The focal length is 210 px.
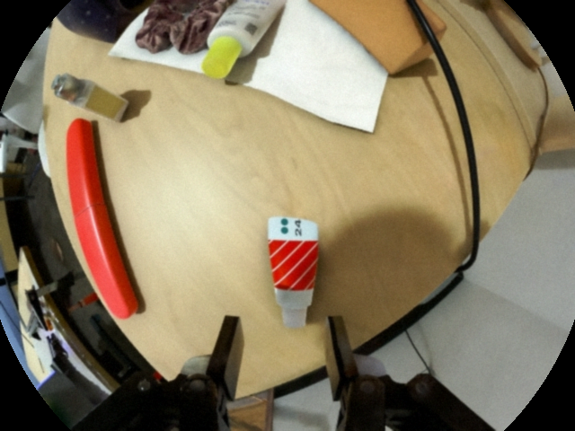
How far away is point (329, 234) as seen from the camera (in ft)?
0.48

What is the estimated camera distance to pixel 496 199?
14.6cm

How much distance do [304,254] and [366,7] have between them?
0.20 meters

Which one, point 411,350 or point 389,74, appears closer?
point 389,74

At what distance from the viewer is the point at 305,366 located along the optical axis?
0.518 ft

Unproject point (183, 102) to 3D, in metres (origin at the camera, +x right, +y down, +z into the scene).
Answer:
(-0.084, -0.091, 0.139)

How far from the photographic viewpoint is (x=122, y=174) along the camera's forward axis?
0.470 feet

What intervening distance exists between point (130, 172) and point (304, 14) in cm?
21.0

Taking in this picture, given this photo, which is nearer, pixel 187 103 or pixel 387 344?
pixel 187 103

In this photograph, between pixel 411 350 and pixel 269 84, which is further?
pixel 411 350

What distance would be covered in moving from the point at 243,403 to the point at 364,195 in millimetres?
1622

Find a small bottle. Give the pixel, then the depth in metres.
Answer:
[94, 102], 0.099 metres

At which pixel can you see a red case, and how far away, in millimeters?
[84, 179], 123 millimeters

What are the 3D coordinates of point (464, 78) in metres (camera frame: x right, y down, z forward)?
(0.190, -0.148, 0.135)

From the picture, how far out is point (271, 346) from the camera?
6.13 inches

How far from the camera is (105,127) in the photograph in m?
0.14

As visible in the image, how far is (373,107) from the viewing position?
5.35 inches

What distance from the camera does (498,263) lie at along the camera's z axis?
1.759 ft

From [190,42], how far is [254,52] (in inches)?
2.30
